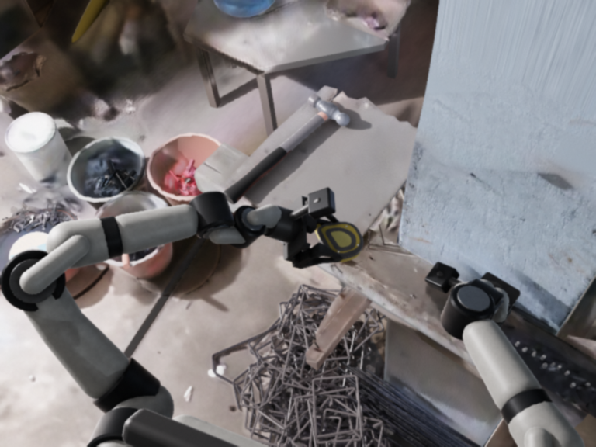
**Question:** Is the surface at [188, 154] out past 3 feet from the camera? Return a boolean.
**Answer:** true

**Question:** Give me the range from the camera to the wooden strut at pixel [336, 329]. Reply in plain English.
**Answer:** Looks like 4.4 feet.

**Question:** Is the white lidded pail at pixel [36, 137] nearer to the point the photo was taken from than the ball peen hammer at pixel [318, 119]? Return a boolean.
**Answer:** false

**Question:** depth of the dark bar at pixel [178, 272]
Reply in plain English.
**Answer:** Close to 8.1 feet.

**Question:** How far does the grey bucket at pixel [91, 177] lie from the point of view of this shot? Reply in plain English.
**Answer:** Close to 8.6 feet.

**Question:** Say the depth of the surface at [182, 164]. Reply in plain English.
**Answer:** Depth: 8.6 feet.

